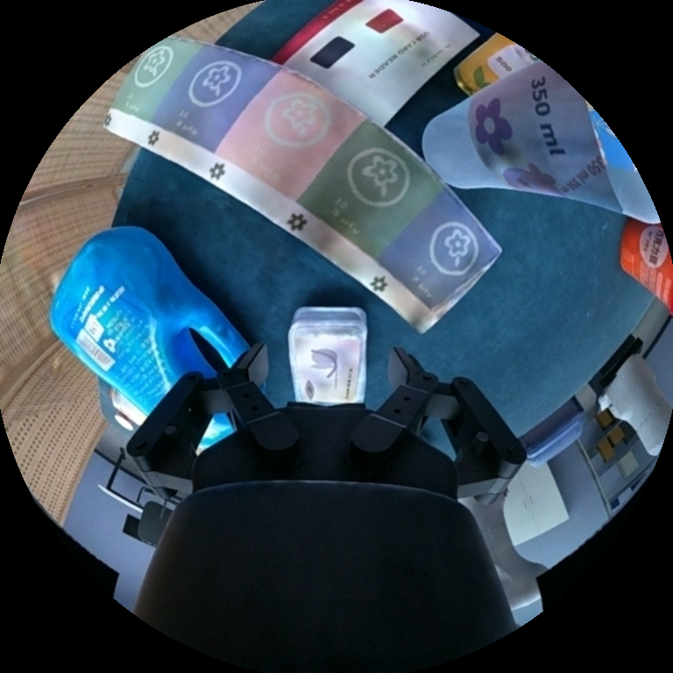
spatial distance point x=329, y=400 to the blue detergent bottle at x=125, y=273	192 millimeters
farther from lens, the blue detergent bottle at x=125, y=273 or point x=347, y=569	The blue detergent bottle at x=125, y=273
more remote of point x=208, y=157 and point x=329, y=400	Point x=329, y=400
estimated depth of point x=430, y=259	117 millimeters
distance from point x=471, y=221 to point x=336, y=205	74 millimeters
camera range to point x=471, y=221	104 millimeters
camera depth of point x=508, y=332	206 millimeters
